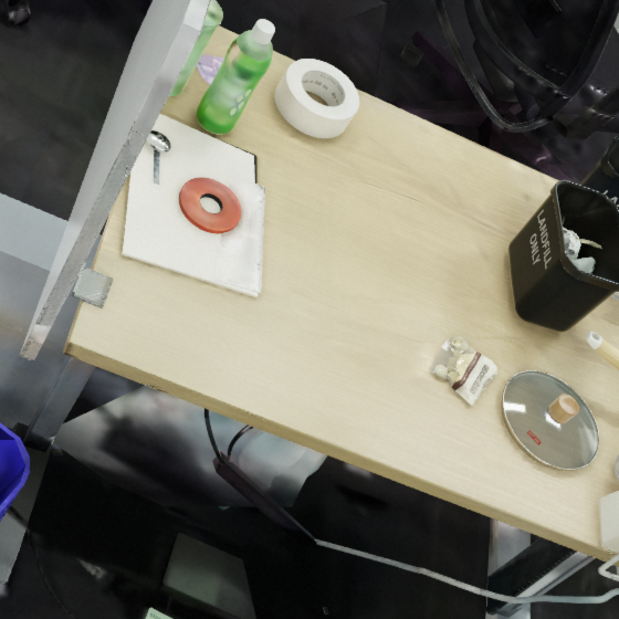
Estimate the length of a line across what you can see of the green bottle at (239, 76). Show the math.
True size ≈ 6.4 cm
Edges: (220, 66), (257, 86)
Apparent size = √((257 − 220)² + (86 − 66)²) = 42 px
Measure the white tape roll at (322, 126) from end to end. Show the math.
True size ≈ 13.2 cm
Edges: (283, 76), (350, 120)
Apparent size = √((350 − 283)² + (120 − 76)²) = 80 px
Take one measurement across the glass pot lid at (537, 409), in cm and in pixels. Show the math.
True size ≈ 16.9 cm
Edges: (508, 380), (590, 462)
Apparent size = √((590 − 508)² + (462 − 380)²) = 116 px
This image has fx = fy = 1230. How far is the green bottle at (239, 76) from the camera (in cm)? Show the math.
Distance from the camera = focal length × true size ÷ apparent size = 1230 × 6.4 ÷ 42 = 187.4 cm
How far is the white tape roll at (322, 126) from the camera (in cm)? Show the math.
Distance from the camera = focal length × true size ÷ apparent size = 1230 × 13.2 ÷ 80 = 202.9 cm
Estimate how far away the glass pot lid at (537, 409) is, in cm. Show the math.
Distance from the camera = focal length × true size ÷ apparent size = 1230 × 16.9 ÷ 116 = 179.2 cm
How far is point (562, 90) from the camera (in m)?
2.886
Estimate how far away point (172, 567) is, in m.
2.265
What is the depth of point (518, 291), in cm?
195.5
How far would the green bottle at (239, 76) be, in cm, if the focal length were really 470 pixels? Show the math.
Distance from the camera = focal length × true size ÷ apparent size = 470 × 6.4 ÷ 42 = 71.6 cm
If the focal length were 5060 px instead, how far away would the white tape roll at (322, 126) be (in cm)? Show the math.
Distance from the camera = focal length × true size ÷ apparent size = 5060 × 13.2 ÷ 80 = 834.9 cm
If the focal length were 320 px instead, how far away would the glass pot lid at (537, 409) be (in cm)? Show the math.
Distance from the camera = focal length × true size ÷ apparent size = 320 × 16.9 ÷ 116 = 46.6 cm
